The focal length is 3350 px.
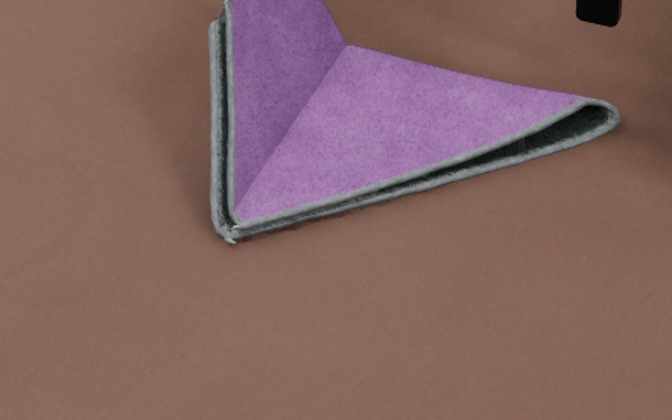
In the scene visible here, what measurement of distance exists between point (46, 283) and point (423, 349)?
202 millimetres

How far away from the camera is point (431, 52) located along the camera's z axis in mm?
1899

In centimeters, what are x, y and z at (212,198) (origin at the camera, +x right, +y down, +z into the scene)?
(-6.6, -0.6, 178.0)

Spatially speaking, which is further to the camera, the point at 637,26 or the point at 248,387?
the point at 637,26

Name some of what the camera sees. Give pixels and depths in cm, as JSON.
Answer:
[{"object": "purple towel", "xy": [415, 119], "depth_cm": 183.6}]

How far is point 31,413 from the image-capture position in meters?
1.682

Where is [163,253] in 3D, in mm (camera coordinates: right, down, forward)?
(-91, 23, 1772)

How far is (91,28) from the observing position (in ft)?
6.292

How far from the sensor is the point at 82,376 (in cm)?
170.2

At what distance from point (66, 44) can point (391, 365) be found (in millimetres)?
321

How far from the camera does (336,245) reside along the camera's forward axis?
69.98 inches

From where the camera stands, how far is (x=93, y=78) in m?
1.883

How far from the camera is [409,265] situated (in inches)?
69.49

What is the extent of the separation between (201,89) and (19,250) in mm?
163

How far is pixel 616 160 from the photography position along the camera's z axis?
182.7cm

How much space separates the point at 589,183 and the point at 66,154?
0.937 ft

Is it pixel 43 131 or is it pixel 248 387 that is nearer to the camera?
pixel 248 387
